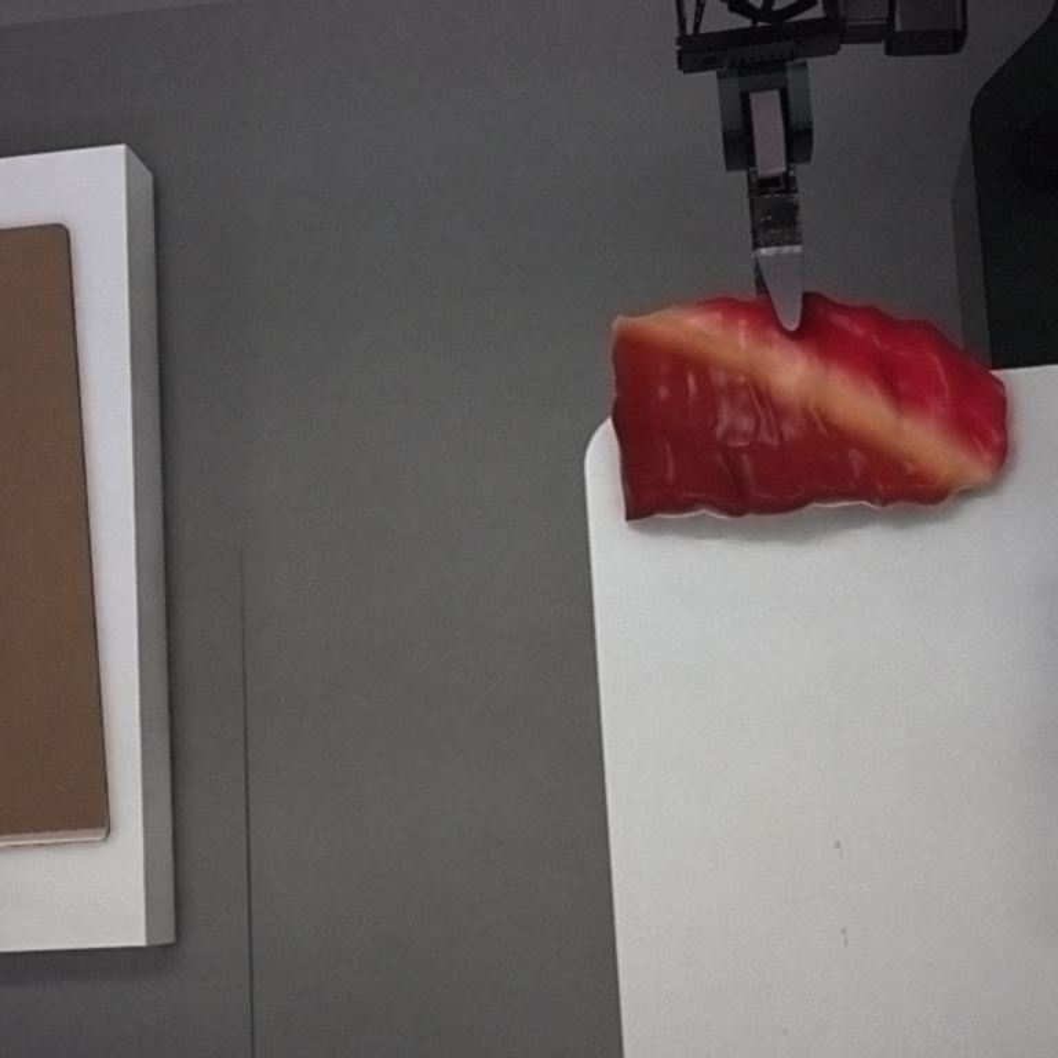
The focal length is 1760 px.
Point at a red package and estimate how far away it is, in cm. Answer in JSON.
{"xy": [701, 429], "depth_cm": 105.3}
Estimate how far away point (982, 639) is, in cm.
105.4
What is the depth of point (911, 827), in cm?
103.8
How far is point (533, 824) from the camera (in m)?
1.850
